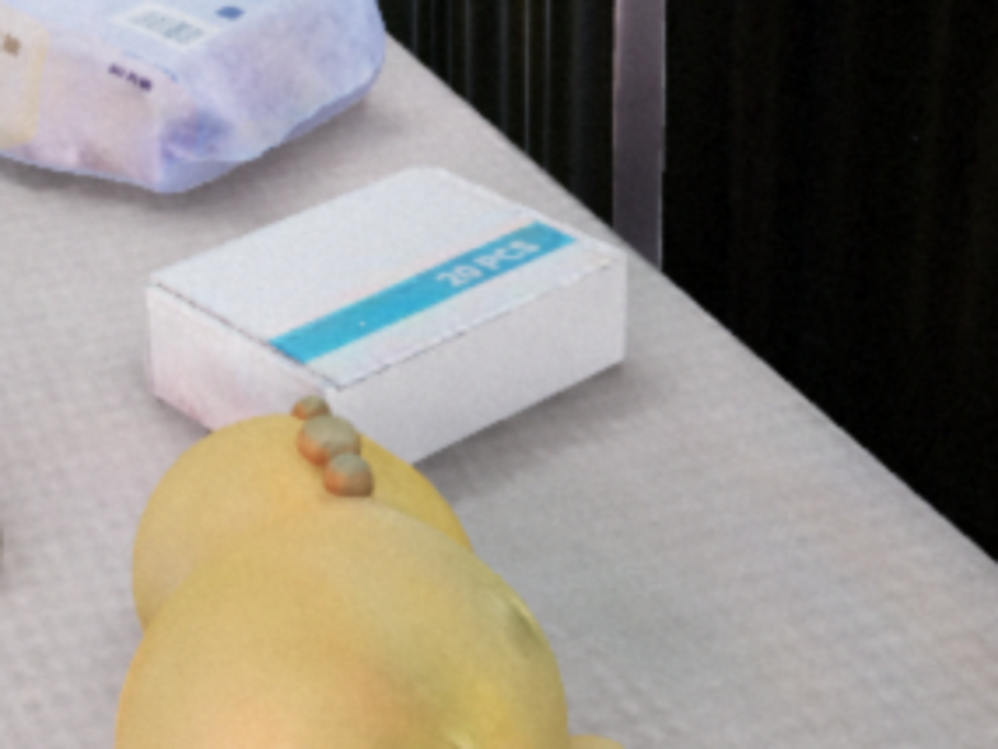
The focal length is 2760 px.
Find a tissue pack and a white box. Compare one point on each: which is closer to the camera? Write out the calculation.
Tissue pack: pixel (222, 36), depth ≈ 102.7 cm
White box: pixel (484, 288), depth ≈ 87.3 cm
Compare the depths: 87.3 < 102.7
Answer: white box
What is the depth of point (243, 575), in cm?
63.8
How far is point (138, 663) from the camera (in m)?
0.643
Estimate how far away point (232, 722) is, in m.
0.605
